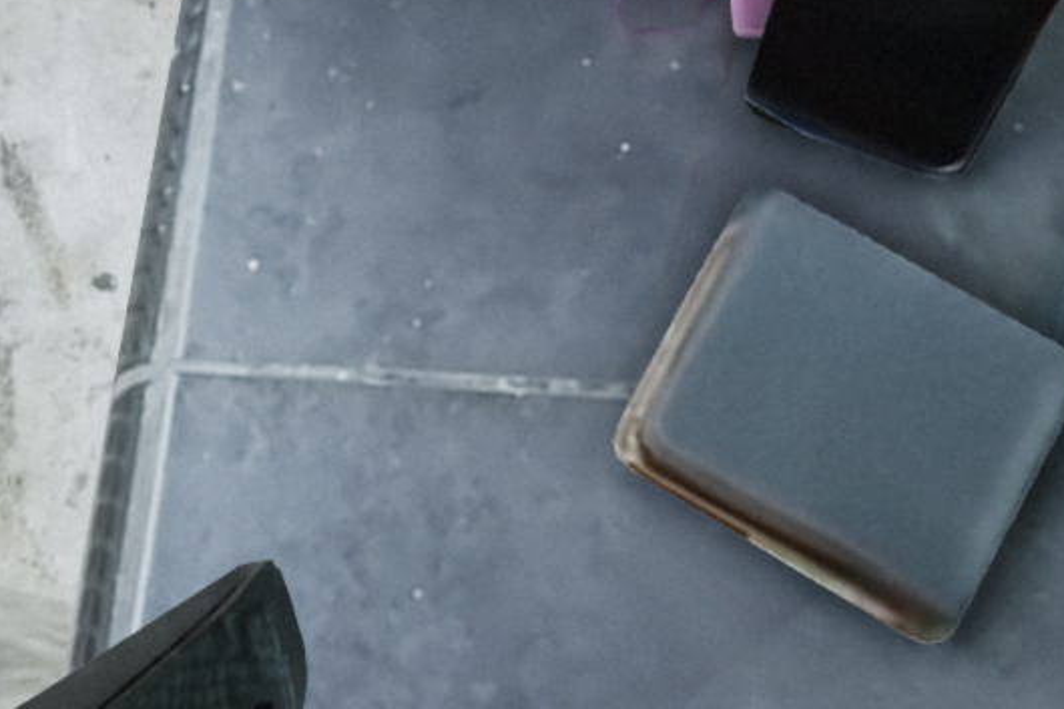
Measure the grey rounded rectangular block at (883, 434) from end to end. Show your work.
Physical span ≈ 10.5 cm
Opposite edges: (673, 319), (1019, 509)
Span in pixels = √((1019 − 673)² + (509 − 319)²) = 395 px
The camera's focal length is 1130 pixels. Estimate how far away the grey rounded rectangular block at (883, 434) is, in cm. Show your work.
Distance = focal length × physical span ÷ span in pixels = 1130 × 10.5 ÷ 395 = 30.0 cm
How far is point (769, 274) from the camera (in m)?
0.315
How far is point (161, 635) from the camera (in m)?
0.086
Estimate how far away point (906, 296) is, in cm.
31.1
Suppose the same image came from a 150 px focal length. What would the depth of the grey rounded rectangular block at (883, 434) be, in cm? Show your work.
Distance = focal length × physical span ÷ span in pixels = 150 × 10.5 ÷ 395 = 4.0 cm
